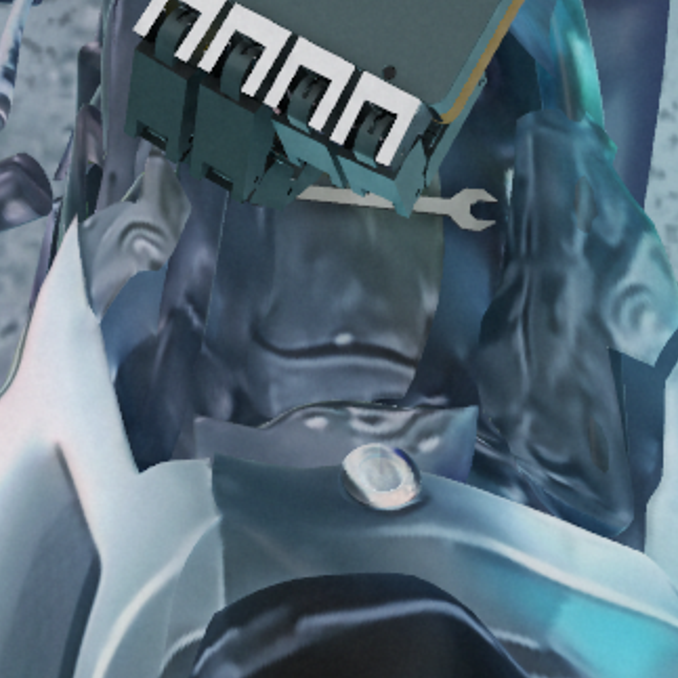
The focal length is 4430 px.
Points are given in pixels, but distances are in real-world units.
[request] What's the as-the-crow-flies distance from the spot at (502, 292) to the spot at (126, 666)? No need to be exact.
[reply] Around 0.3 m.
[request] What's the as-the-crow-flies distance from the silver flat wrench at (458, 213) to the spot at (219, 223)? No need to be exact.
[reply] Around 0.1 m.
[request] What's the as-the-crow-flies distance from the spot at (229, 28) to the spot at (244, 536)? No need to be exact.
[reply] Around 0.2 m.
[request] What's the as-the-crow-flies distance from the spot at (97, 418) to the spot at (622, 156)? No need to be exact.
[reply] Around 0.5 m.
[request] Tell me the distance from the viewpoint to the silver flat wrench at (458, 213). No need to be exact.
[reply] Around 1.9 m.
[request] Is the distance from the camera to the spot at (126, 666) smaller than the distance from the camera to the spot at (622, 156)? Return a boolean.
[reply] True
